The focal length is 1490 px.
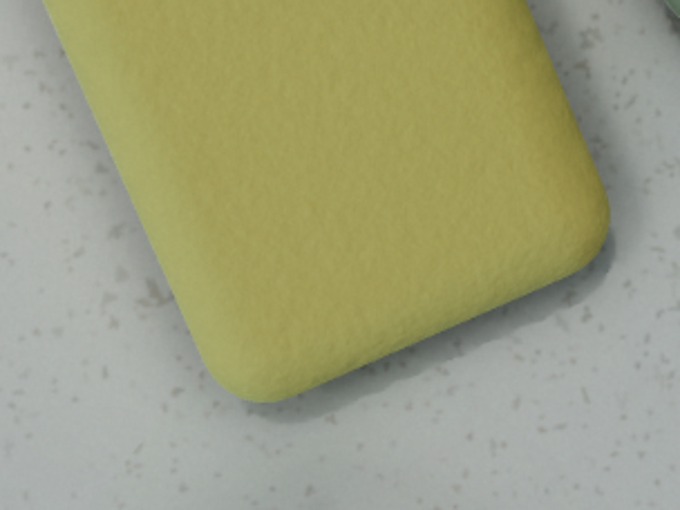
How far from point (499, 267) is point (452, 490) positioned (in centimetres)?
5.6

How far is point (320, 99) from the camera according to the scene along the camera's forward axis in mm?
275

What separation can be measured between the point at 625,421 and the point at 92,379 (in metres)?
0.109

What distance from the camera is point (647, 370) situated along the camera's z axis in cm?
30.8

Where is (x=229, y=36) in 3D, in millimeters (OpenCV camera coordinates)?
(-20, -40, 274)

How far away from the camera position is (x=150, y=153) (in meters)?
0.277

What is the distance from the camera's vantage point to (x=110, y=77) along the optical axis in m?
0.277

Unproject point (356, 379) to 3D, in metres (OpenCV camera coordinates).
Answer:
(0.004, 0.025, 0.308)

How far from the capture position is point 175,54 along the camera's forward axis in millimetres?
275

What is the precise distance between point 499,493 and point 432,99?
0.087 meters

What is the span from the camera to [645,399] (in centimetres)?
30.8

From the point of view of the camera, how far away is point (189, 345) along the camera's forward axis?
308 millimetres

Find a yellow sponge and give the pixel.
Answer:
[347, 92]

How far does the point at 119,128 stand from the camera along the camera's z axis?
0.279 m
